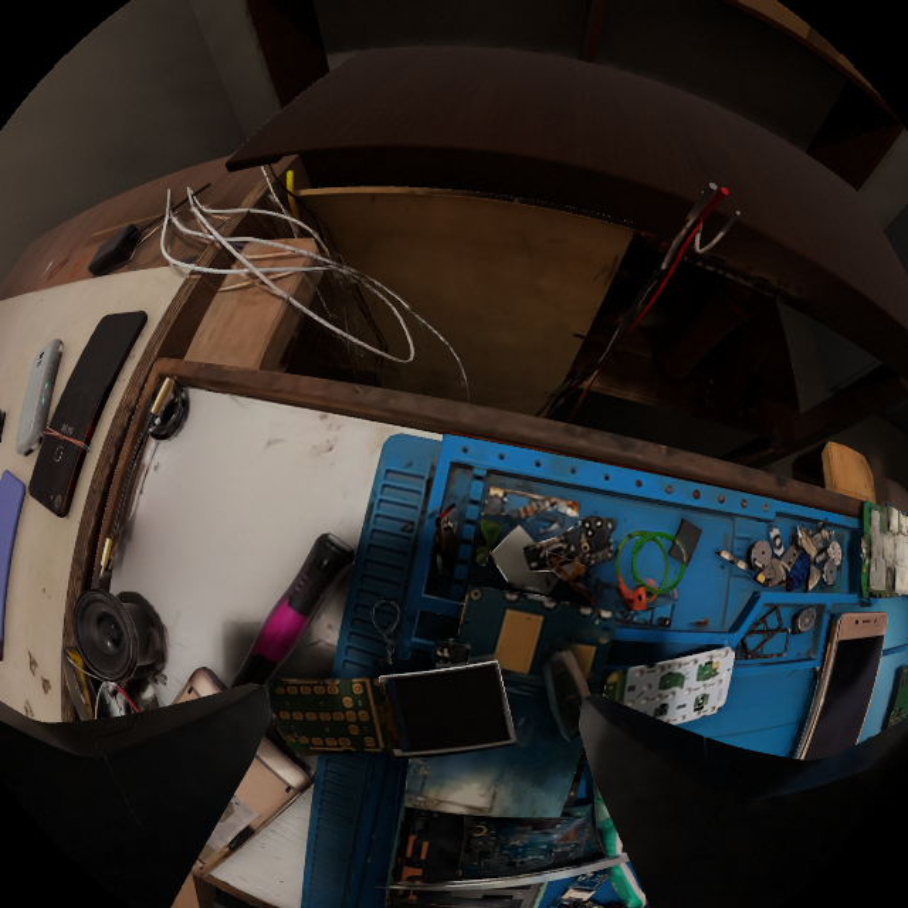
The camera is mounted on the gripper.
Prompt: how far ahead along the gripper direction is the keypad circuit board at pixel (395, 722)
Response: 2.1 inches

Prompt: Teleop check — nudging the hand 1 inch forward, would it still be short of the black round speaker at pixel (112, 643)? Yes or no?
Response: yes

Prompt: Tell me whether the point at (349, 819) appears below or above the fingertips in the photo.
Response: below

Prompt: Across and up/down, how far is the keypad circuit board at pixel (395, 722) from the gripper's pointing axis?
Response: left by 0.6 inches, then down by 1.6 inches

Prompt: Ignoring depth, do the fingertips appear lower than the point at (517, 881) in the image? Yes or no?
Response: no

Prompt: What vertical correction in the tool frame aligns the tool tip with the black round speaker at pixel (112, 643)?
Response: down by 1.2 inches

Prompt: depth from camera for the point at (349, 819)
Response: 4.7 inches

